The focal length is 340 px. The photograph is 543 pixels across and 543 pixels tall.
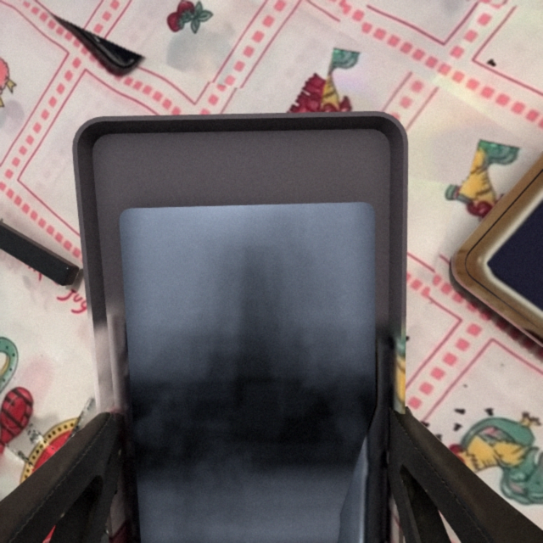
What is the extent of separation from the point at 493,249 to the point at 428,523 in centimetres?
9.8

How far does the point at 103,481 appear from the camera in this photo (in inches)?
3.26

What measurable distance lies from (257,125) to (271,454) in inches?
3.45

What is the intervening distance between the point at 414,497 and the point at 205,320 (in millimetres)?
68

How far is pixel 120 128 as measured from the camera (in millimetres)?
86

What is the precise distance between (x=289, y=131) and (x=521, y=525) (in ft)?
0.304

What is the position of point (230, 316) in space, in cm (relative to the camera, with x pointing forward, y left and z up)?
(8.9, 1.1, -1.2)

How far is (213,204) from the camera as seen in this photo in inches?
3.51

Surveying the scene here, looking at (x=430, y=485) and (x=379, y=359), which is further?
(x=379, y=359)

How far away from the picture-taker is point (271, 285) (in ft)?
0.290

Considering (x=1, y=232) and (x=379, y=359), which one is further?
(x=1, y=232)

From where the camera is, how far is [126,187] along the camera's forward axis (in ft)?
0.292

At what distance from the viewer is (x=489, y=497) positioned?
2.43 inches

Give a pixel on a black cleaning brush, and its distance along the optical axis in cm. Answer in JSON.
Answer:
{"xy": [25, 255], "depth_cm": 16.6}

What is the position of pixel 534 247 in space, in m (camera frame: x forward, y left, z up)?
(0.127, -0.099, 0.009)

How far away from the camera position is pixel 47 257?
164 millimetres

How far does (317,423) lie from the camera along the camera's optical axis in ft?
0.302

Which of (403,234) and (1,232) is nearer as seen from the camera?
(403,234)
